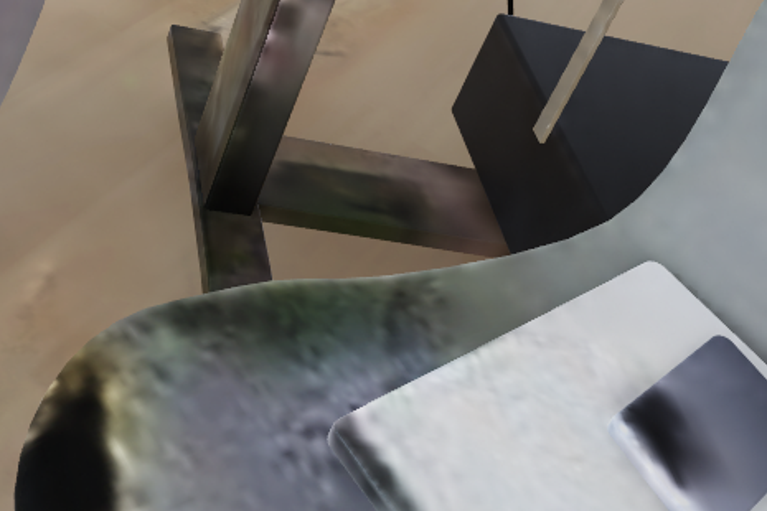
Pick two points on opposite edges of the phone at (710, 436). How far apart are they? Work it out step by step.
True size ≈ 8.3 cm
Edge pixels: (663, 377), (761, 500)
Apparent size = sqrt((761 - 663)^2 + (500 - 377)^2) = 157 px
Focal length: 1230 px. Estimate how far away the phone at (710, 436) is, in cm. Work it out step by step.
Depth = focal length * true size / apparent size = 1230 * 8.3 / 157 = 65.0 cm
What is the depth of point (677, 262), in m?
0.80
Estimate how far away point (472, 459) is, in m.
0.61
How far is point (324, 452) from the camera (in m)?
0.61
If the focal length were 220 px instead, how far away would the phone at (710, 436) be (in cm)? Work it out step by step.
Depth = focal length * true size / apparent size = 220 * 8.3 / 157 = 11.6 cm
